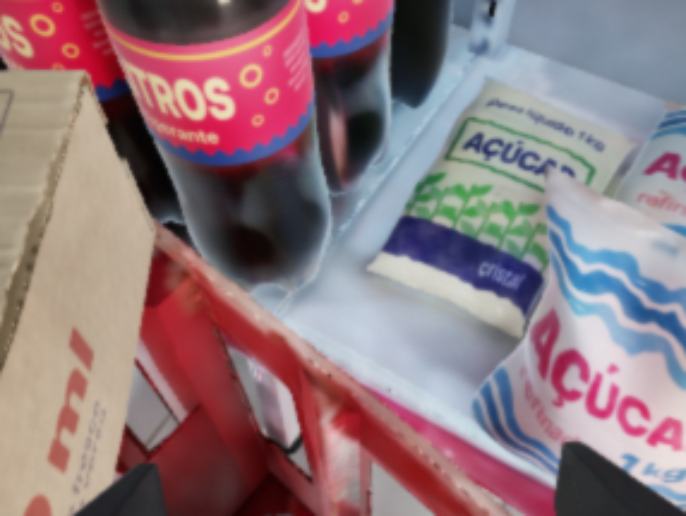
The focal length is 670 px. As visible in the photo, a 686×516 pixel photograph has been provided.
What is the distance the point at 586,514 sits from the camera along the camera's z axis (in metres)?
0.094

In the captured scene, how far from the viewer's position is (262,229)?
1.352 feet

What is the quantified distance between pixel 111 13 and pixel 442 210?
257mm

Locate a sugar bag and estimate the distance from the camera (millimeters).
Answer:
(495, 181), 486 millimeters

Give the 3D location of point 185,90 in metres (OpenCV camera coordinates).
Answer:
(-0.075, -0.080, 0.323)

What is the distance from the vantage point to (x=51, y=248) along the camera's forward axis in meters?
0.215

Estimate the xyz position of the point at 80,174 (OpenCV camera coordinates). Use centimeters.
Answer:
(-9.4, -3.0, 24.1)

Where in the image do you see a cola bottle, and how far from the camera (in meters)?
(250, 94), 0.332 meters

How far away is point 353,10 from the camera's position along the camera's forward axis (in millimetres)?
396

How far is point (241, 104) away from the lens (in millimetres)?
334

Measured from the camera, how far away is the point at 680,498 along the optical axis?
36.8cm

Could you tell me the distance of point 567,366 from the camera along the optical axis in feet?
1.086

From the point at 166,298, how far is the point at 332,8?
19.2cm

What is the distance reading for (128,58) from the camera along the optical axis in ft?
1.059
